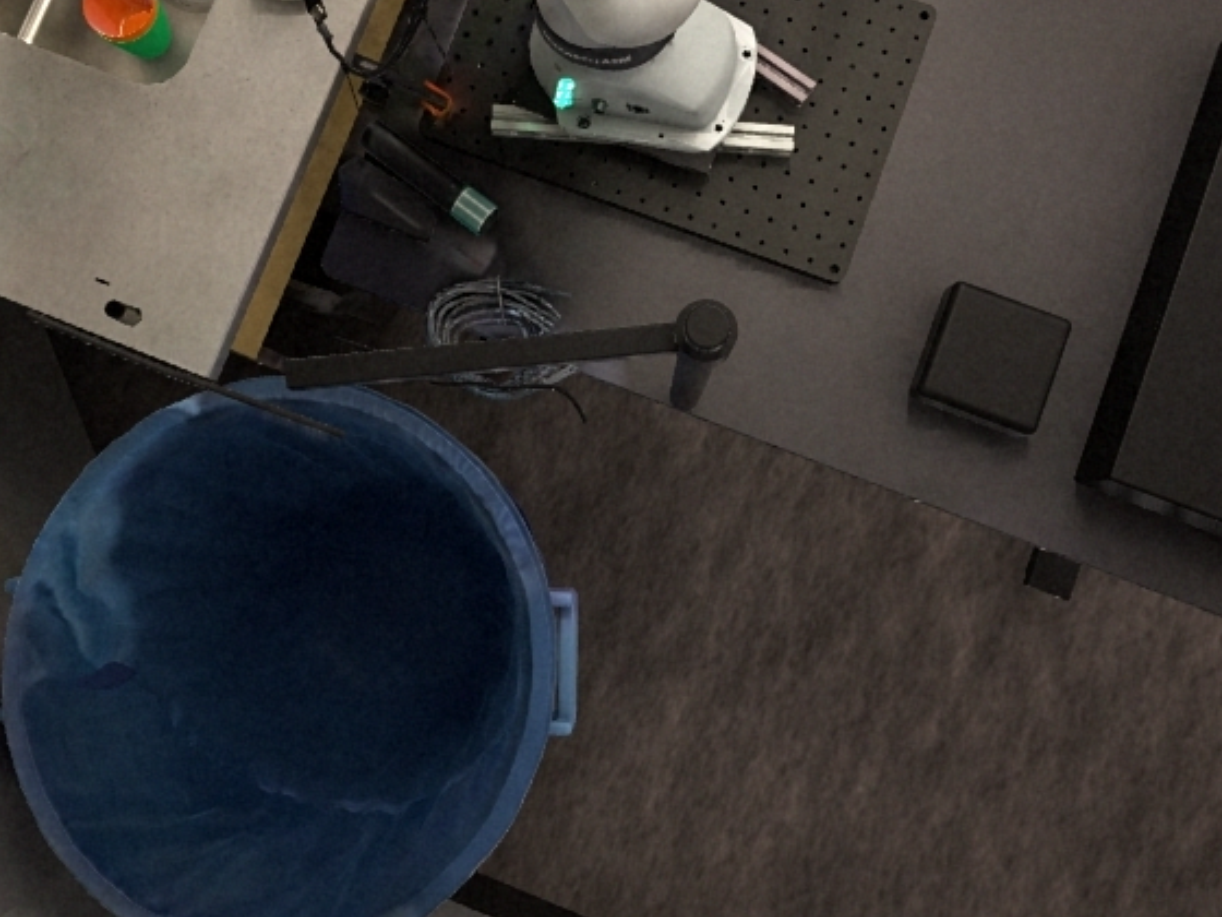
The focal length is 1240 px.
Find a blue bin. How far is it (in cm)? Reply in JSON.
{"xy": [286, 588], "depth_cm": 186.0}
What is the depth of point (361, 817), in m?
1.500
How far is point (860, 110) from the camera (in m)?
1.253
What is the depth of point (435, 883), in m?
1.192
